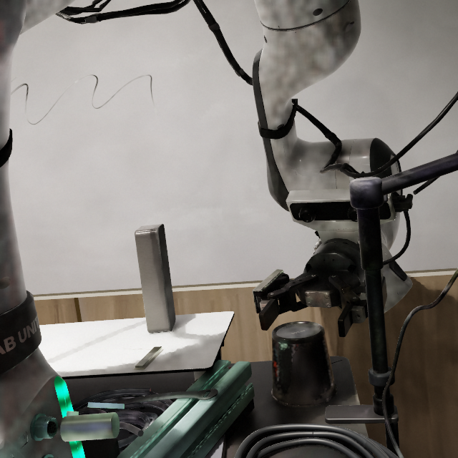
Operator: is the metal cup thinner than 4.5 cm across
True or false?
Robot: False.
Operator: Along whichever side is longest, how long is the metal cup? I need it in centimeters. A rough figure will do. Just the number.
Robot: 9
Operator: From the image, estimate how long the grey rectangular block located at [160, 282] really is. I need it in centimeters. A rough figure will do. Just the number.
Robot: 13
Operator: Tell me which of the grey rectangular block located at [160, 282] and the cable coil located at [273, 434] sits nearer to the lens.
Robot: cable coil
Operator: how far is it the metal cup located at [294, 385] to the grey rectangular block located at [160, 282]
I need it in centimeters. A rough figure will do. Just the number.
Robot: 20
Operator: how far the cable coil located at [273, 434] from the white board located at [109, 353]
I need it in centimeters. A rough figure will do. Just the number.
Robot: 22
